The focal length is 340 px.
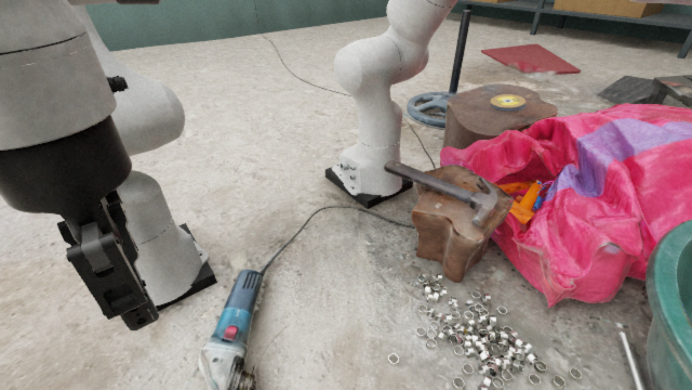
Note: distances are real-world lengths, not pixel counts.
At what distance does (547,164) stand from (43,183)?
924 mm

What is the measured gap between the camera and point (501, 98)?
1117 millimetres

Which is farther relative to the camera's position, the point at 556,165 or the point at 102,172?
the point at 556,165

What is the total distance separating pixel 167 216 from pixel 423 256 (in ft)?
1.724

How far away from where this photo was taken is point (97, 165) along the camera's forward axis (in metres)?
0.217

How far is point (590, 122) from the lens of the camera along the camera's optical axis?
787 millimetres

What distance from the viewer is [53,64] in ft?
0.585

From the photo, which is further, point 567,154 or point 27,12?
point 567,154

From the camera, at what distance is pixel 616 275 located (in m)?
0.588

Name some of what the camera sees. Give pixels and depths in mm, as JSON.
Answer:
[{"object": "grey wheel", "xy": [438, 96], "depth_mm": 1526}, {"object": "long rod", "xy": [636, 384], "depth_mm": 535}, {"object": "blue angle grinder", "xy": [218, 373], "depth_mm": 498}, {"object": "yellow cutting disc", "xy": [500, 102], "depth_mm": 1093}]

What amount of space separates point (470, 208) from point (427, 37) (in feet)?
1.139

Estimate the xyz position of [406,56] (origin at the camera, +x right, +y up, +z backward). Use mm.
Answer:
(132, 302, -747)

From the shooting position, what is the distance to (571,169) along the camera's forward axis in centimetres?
78.3

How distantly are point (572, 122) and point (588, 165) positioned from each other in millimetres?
109

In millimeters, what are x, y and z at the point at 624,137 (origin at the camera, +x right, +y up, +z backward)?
(609, 127, -745)

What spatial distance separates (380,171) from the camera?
89.2 centimetres

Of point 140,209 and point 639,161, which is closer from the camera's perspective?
point 140,209

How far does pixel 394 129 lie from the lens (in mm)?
836
